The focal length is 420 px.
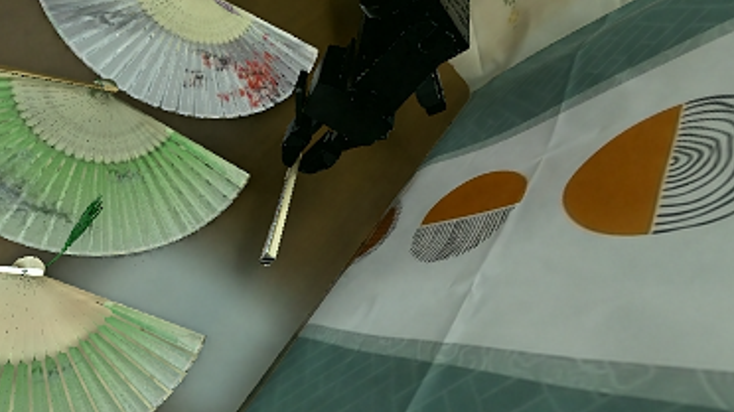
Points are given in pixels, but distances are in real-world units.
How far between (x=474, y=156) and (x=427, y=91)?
0.127 metres

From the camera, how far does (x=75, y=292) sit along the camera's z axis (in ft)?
1.335

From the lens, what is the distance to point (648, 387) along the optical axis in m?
0.225

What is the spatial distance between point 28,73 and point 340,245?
1.383ft

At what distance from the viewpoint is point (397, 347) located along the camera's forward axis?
38.8 cm

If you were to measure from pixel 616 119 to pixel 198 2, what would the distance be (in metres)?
0.536

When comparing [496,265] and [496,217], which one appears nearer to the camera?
[496,265]

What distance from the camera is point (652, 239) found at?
0.302 m

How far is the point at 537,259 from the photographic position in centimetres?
35.7

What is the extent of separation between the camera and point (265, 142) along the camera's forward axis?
23.16 inches

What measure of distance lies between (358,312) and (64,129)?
0.389 meters

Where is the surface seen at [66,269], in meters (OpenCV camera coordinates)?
(-0.325, 0.069, 0.413)

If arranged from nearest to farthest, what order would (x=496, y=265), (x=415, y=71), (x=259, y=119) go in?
(x=415, y=71), (x=496, y=265), (x=259, y=119)

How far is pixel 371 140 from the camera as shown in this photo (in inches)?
16.00

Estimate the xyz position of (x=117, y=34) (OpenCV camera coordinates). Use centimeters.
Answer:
(-32.0, -21.5, 51.0)

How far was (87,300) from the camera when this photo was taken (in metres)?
0.410
